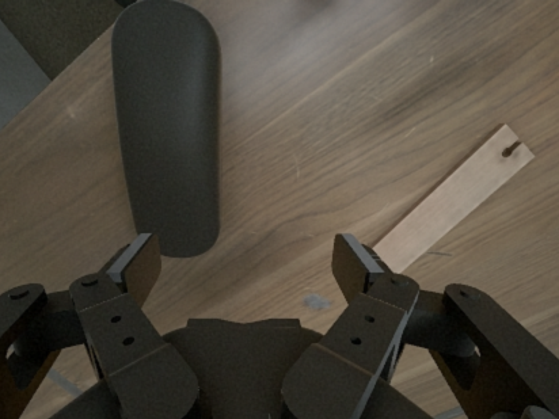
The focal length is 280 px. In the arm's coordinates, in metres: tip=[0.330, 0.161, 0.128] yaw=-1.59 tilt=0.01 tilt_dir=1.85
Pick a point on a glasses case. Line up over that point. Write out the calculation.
Glasses case: at (156, 86)
Going straight down, the gripper lands at: (248, 198)
Offset right in the image ≈ -0.050 m
Offset up in the image ≈ 0.077 m
Image right, in the arm's axes = (cos(yaw), sin(yaw)) = (cos(-1.59), sin(-1.59)) = (-0.019, -1.000)
Image up, in the arm's axes = (-sin(yaw), cos(yaw)) = (1.000, -0.019)
Move = offset right × image right + offset up × image up = -0.050 × (-0.019, -1.000) + 0.077 × (1.000, -0.019) = (0.078, 0.049) m
Goal = tip + move = (0.330, 0.161) + (0.078, 0.049) = (0.408, 0.210) m
Distance to move = √(0.078² + 0.049²) = 0.092 m
Lined up before the move (within 0.02 m)? 0.092 ≥ 0.02, so no
